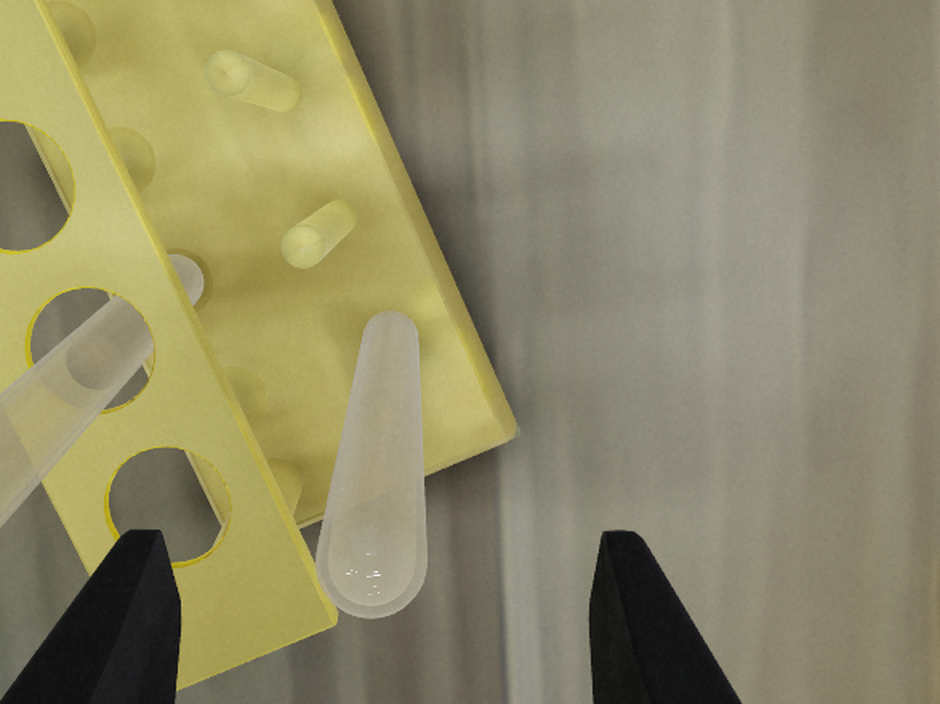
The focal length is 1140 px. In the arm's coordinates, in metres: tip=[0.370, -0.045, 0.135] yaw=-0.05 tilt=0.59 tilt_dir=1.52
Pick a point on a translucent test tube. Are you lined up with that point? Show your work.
Translucent test tube: at (378, 469)
Where the gripper would land: (410, 288)
Gap right in the picture ≈ -0.002 m
Gap up in the picture ≈ -0.005 m
Picture right, in the arm's axes = (cos(yaw), sin(yaw)) = (cos(-0.05), sin(-0.05)) = (0.999, -0.050)
Picture up, in the arm's axes = (-sin(yaw), cos(yaw)) = (0.050, 0.999)
Move = gap right · picture right + gap up · picture up = -0.002 · (0.999, -0.050) + (-0.005) · (0.050, 0.999) = (-0.002, -0.005) m
Target = tip + move = (0.370, -0.045) + (-0.002, -0.005) = (0.368, -0.050) m
Length of the move = √((-0.002)² + (-0.005)²) = 0.005 m
Lined up (within 0.02 m)? 0.005 < 0.02, so yes
